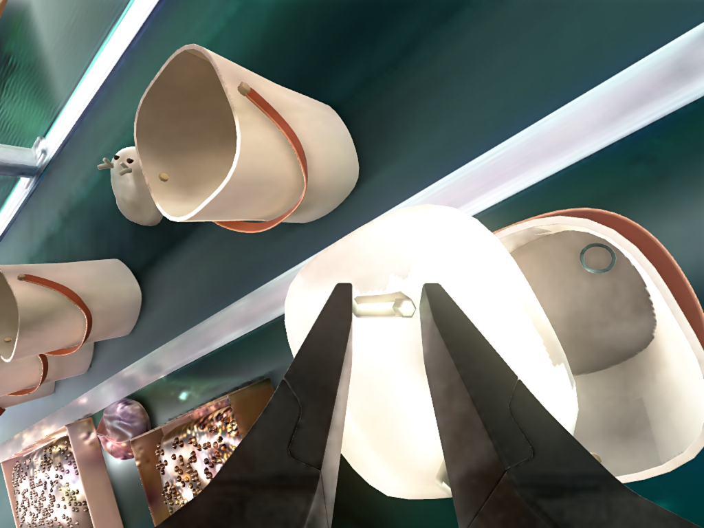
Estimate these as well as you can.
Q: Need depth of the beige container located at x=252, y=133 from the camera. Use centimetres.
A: 25.0 cm.
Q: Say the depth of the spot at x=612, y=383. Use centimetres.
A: 23.6 cm.
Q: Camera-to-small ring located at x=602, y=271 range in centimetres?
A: 26.2 cm.
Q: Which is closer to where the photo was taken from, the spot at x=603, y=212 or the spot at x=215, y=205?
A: The spot at x=603, y=212.
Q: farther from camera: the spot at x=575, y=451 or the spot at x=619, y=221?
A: The spot at x=619, y=221.
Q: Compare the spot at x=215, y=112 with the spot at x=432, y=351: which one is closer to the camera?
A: The spot at x=432, y=351.
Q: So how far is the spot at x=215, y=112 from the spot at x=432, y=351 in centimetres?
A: 31.3 cm.
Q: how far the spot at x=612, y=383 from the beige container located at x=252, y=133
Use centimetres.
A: 26.5 cm.
